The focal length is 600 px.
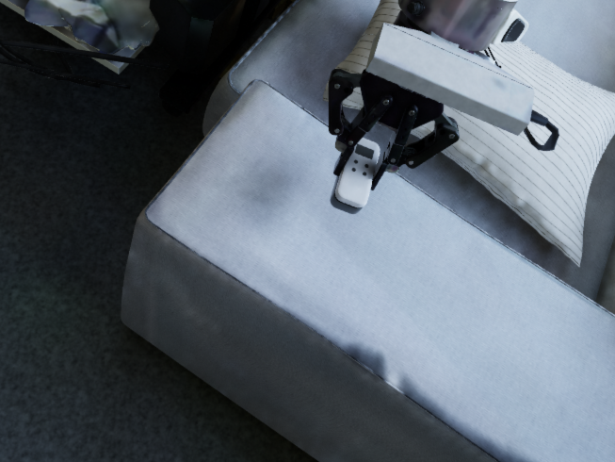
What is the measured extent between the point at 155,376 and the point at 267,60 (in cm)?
55.5

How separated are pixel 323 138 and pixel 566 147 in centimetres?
33.0

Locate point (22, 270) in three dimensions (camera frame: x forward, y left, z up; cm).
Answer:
(101.9, 48.7, -6.6)

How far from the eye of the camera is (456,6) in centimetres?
46.1

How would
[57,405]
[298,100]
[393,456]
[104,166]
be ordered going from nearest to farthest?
[393,456] → [298,100] → [57,405] → [104,166]

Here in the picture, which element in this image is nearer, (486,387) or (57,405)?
(486,387)

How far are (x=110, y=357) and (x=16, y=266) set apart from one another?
0.226 m

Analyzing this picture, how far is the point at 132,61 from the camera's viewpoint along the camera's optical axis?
988 mm

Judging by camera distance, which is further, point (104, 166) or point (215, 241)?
point (104, 166)

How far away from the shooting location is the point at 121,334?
102.7 cm

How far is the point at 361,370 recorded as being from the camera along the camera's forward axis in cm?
61.5

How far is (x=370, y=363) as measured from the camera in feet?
2.010

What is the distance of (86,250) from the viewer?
3.494 feet

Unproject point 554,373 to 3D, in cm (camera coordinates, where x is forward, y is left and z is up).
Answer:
(66.2, -26.7, -15.3)

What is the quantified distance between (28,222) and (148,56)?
448 millimetres

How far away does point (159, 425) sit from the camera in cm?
98.9

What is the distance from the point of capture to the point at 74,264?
3.443 ft
